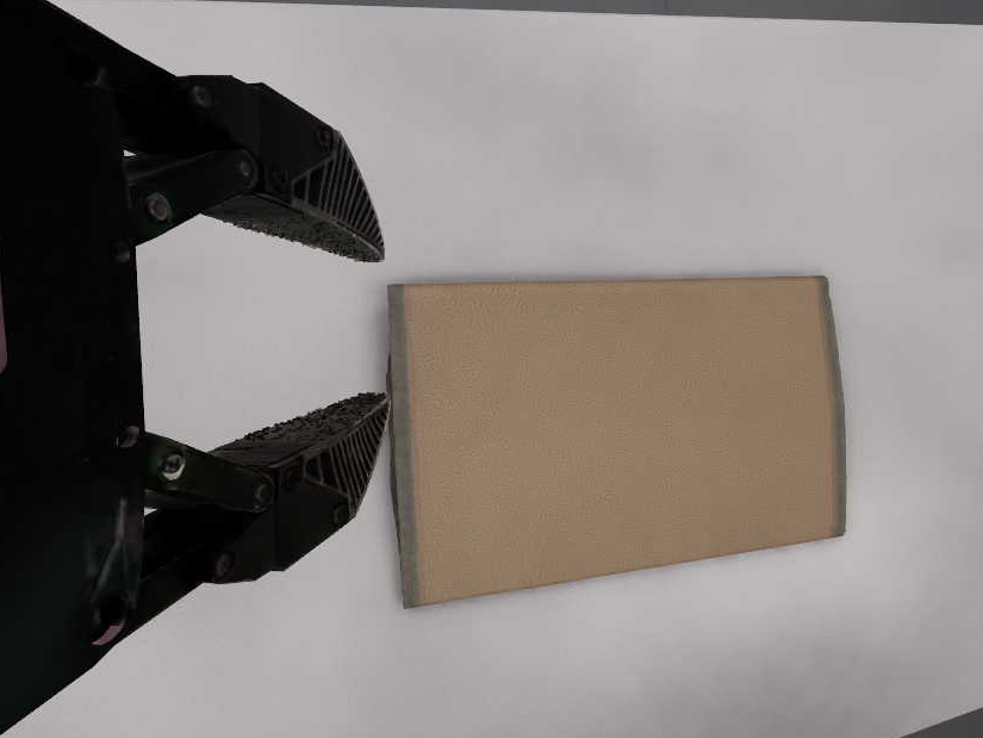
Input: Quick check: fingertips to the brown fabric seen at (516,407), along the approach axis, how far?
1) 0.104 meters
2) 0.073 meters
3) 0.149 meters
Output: 3
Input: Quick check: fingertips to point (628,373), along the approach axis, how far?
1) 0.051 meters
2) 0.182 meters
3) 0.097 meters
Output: 2
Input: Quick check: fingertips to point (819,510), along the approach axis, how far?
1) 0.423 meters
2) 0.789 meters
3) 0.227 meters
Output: 3
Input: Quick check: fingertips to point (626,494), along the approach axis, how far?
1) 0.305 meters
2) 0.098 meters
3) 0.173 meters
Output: 3
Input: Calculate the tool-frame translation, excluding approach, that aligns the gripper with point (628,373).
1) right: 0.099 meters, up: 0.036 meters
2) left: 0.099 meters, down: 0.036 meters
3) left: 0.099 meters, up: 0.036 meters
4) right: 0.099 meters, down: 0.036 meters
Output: 4
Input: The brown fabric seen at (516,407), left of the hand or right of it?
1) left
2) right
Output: 2
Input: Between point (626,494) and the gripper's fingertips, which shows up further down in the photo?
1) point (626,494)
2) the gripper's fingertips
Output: 1
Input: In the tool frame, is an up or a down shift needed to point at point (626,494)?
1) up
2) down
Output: 2
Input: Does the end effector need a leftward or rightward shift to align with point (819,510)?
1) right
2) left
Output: 1
